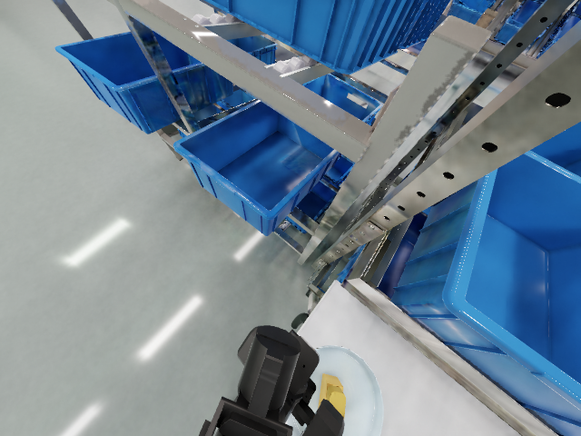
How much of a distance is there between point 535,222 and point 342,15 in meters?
0.686

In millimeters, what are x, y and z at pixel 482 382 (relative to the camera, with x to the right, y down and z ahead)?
(341, 293, 326)

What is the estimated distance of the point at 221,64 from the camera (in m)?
0.322

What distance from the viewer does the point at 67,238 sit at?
126.9cm

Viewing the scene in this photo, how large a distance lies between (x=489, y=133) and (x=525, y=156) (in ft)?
1.399

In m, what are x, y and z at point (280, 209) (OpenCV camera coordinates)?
(-0.024, -0.021, 0.454)

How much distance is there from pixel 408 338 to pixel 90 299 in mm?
1694

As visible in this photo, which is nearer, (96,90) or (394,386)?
(394,386)

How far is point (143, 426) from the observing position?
0.943 metres

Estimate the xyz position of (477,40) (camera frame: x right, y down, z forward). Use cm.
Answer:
(14.6, -13.9, 14.3)

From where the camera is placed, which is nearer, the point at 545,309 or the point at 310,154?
the point at 545,309

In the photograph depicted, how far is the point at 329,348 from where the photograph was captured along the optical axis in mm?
384

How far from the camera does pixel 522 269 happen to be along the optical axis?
47.0 centimetres

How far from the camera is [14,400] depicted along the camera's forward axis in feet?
3.141

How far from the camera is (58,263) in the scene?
47.53 inches

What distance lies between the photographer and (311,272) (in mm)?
1259

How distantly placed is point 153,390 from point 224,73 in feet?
4.941

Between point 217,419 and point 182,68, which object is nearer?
point 217,419

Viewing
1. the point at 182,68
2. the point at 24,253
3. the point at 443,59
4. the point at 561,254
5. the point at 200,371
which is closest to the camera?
the point at 443,59

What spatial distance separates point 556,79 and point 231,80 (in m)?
0.394

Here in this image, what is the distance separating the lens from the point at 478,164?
0.204m

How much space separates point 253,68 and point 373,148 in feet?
0.767

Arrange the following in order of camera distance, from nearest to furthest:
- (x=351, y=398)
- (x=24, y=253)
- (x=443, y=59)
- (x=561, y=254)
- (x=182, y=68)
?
(x=443, y=59) → (x=351, y=398) → (x=561, y=254) → (x=182, y=68) → (x=24, y=253)
